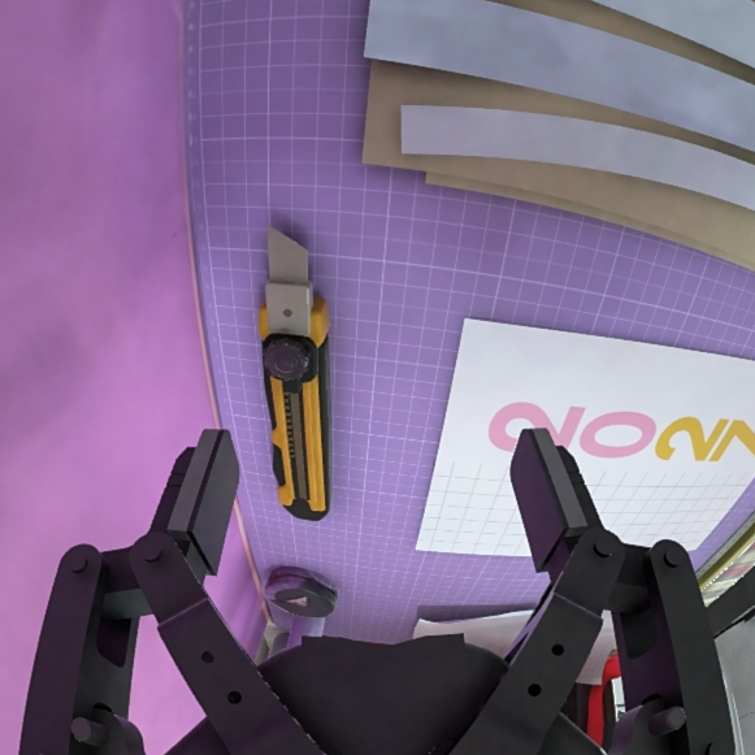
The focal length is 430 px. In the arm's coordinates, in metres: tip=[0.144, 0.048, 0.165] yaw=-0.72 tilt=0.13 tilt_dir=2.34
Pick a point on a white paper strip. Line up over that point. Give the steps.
White paper strip: pixel (435, 27)
Where the gripper would land: (394, 316)
Gap right in the picture ≈ 0.011 m
Gap up in the picture ≈ 0.120 m
Picture right, in the arm's axes = (cos(yaw), sin(yaw)) = (cos(-0.72), sin(-0.72)) = (0.752, -0.659)
Picture up, in the arm's axes = (-sin(yaw), cos(yaw)) = (0.659, 0.752)
Move = gap right × picture right + gap up × picture up = 0.011 × (0.752, -0.659) + 0.120 × (0.659, 0.752) = (0.087, 0.083) m
Goal = tip + move = (0.144, 0.048) + (0.087, 0.083) = (0.231, 0.131) m
Distance to move = √(0.087² + 0.083²) = 0.120 m
Lined up before the move (within 0.02 m)? 0.120 ≥ 0.02, so no
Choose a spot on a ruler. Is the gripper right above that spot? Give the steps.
Ruler: pixel (738, 543)
Where the gripper would land: (394, 316)
Gap right in the picture ≈ 0.322 m
Gap up in the picture ≈ -0.186 m
Picture right, in the arm's axes = (cos(yaw), sin(yaw)) = (cos(-0.72), sin(-0.72)) = (0.752, -0.659)
Picture up, in the arm's axes = (-sin(yaw), cos(yaw)) = (0.659, 0.752)
Move = gap right × picture right + gap up × picture up = 0.322 × (0.752, -0.659) + (-0.186) × (0.659, 0.752) = (0.120, -0.352) m
Goal = tip + move = (0.144, 0.048) + (0.120, -0.352) = (0.264, -0.304) m
Distance to move = √(0.120² + (-0.352)²) = 0.372 m
Lined up (within 0.02 m)? 0.372 ≥ 0.02, so no
